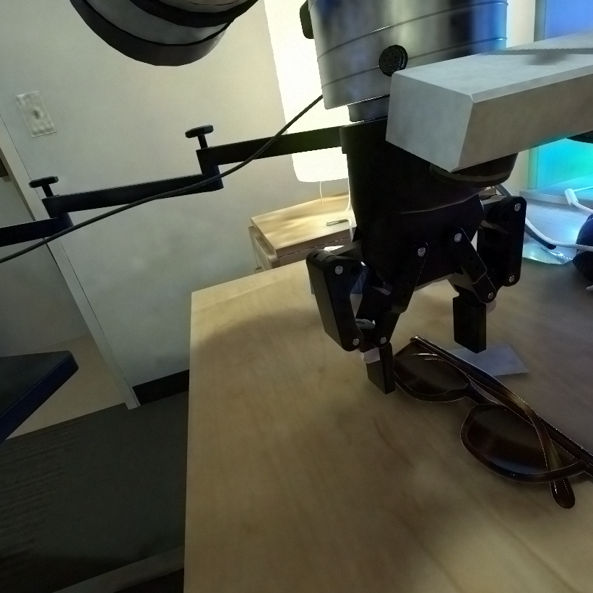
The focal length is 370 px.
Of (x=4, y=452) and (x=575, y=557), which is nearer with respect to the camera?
(x=575, y=557)

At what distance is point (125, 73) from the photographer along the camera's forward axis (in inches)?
43.86

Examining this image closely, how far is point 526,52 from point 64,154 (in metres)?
1.376

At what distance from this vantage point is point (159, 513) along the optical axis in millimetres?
1075

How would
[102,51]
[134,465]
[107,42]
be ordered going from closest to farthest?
[107,42], [102,51], [134,465]

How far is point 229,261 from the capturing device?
142.3cm

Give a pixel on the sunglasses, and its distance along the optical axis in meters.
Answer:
[487, 428], 0.227 meters

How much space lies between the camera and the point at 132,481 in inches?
47.24

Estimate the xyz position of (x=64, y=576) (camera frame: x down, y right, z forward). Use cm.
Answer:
(73.8, -61.5, 95.7)

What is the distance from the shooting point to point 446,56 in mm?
153

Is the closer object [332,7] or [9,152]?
[332,7]

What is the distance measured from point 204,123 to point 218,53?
0.215 metres

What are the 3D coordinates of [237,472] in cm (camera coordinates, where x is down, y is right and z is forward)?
(11.1, -3.9, 23.5)

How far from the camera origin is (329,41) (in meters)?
0.169

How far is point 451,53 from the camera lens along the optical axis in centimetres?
15.3

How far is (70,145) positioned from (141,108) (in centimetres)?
25.8

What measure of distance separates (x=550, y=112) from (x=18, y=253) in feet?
1.381

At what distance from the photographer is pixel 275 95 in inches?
49.21
